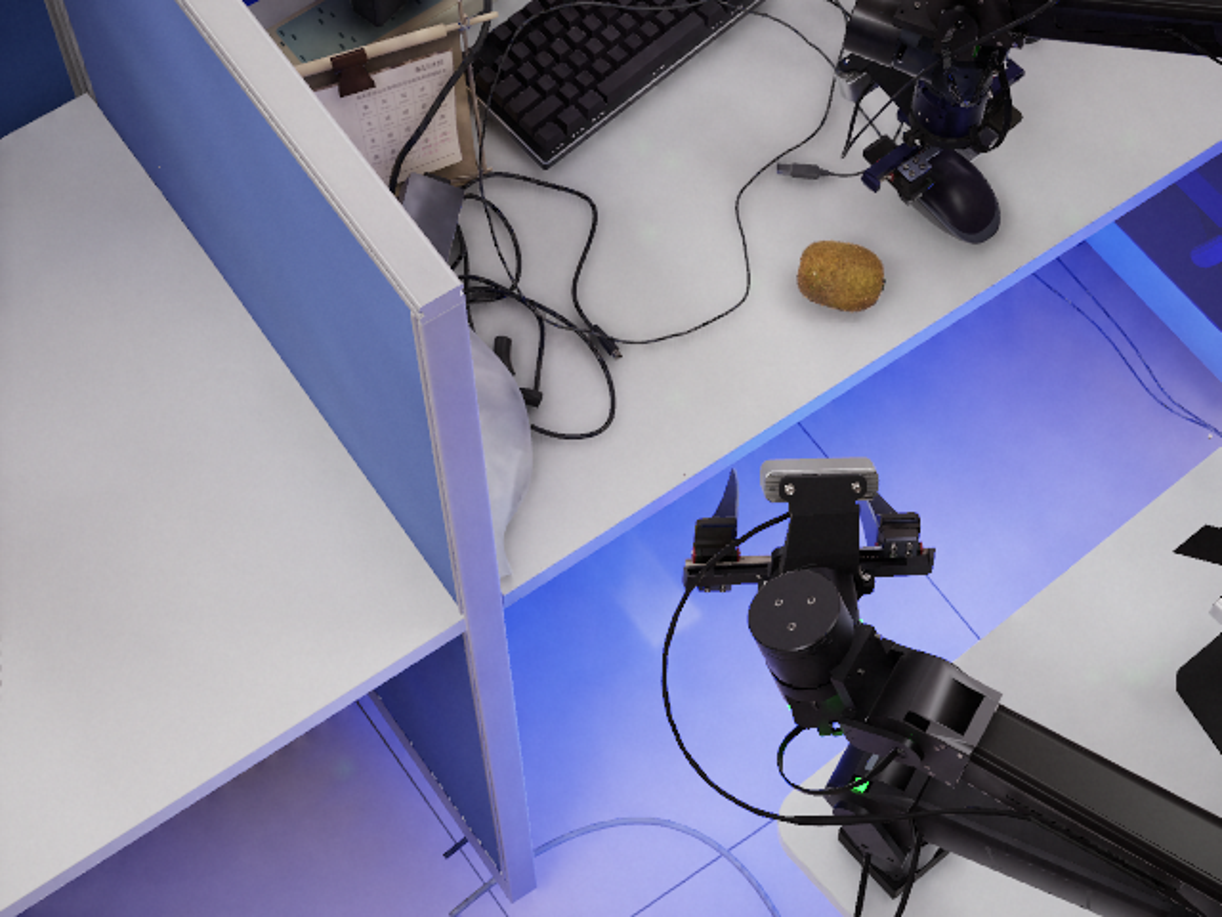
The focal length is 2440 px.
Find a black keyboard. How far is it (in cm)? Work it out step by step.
Location: (581, 85)
Endpoints: (572, 6), (642, 95)
Size in pixels = √((642 - 572)² + (95 - 6)²) = 113 px
Physical size ≈ 10.2 cm
Distance = focal length · physical size / size in pixels = 2440 · 10.2 / 113 = 220.2 cm
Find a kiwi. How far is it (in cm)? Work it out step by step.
Location: (848, 285)
Endpoints: (800, 265), (883, 286)
Size in pixels = √((883 - 800)² + (286 - 265)²) = 86 px
Physical size ≈ 7.0 cm
Distance = focal length · physical size / size in pixels = 2440 · 7.0 / 86 = 198.6 cm
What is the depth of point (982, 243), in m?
2.046
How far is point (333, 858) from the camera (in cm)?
256.4
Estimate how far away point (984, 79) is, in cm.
184.6
